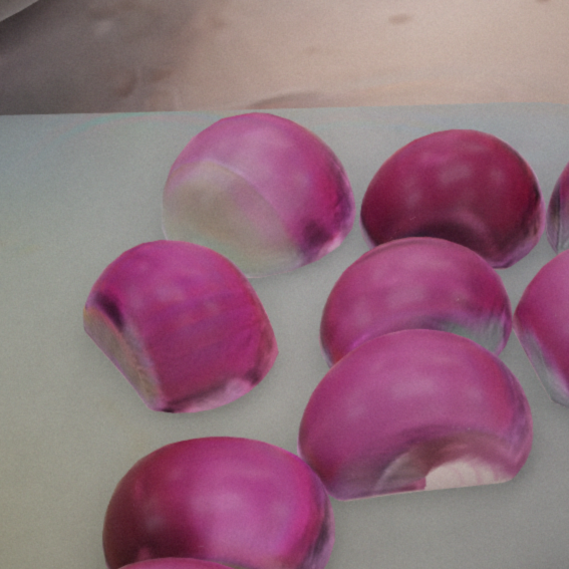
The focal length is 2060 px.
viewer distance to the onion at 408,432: 44.0 centimeters
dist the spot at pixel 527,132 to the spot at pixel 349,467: 13.0 centimeters
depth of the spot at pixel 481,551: 43.9 centimeters
